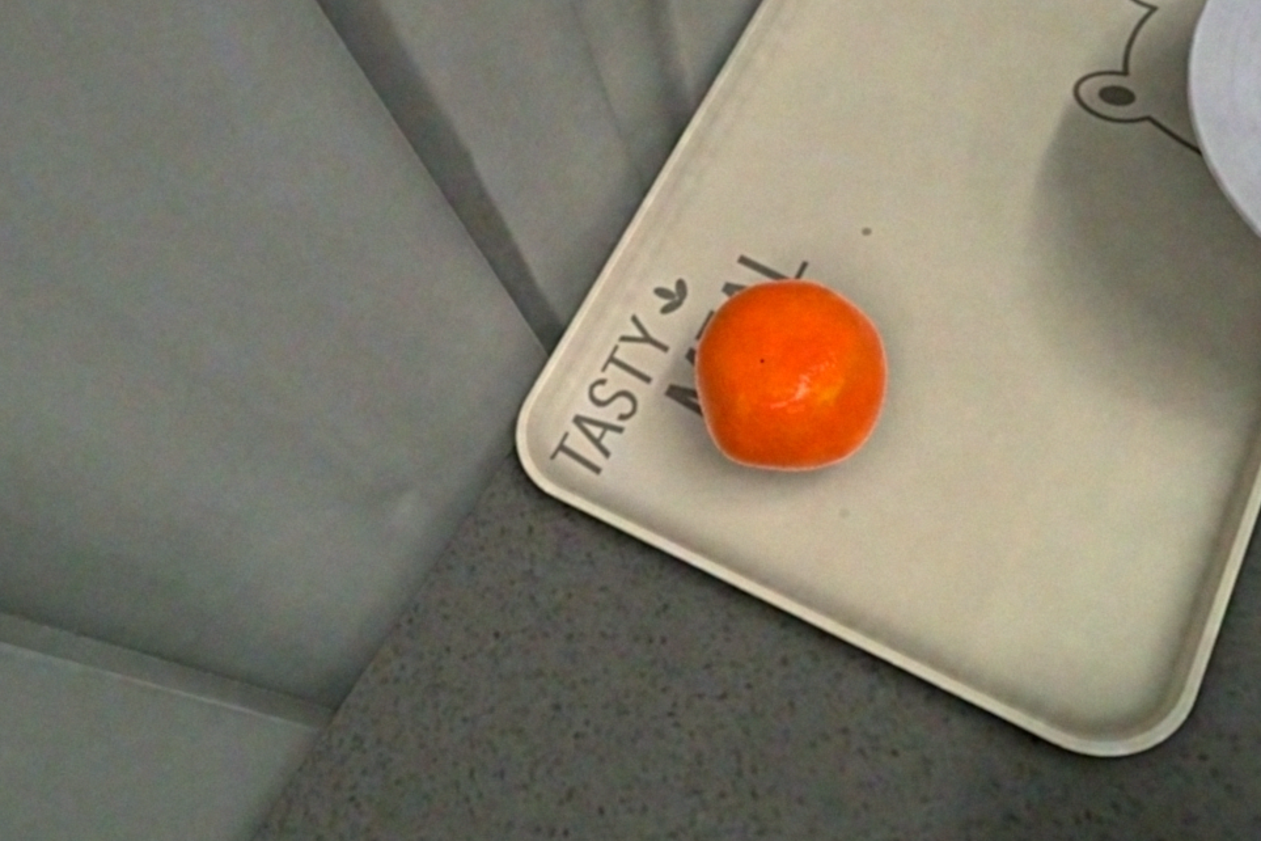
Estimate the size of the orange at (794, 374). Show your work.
True size ≈ 7.2 cm
Edge pixels: (695, 374), (886, 374)
Apparent size = 886 - 695 = 191 px
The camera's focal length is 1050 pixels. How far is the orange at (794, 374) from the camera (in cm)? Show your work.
Depth = focal length · true size / apparent size = 1050 · 7.2 / 191 = 39.6 cm
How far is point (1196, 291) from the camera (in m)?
0.423
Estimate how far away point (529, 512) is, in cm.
45.6
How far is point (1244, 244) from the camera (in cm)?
42.7
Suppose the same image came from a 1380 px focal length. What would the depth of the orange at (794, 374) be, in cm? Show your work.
Depth = focal length · true size / apparent size = 1380 · 7.2 / 191 = 52.0 cm
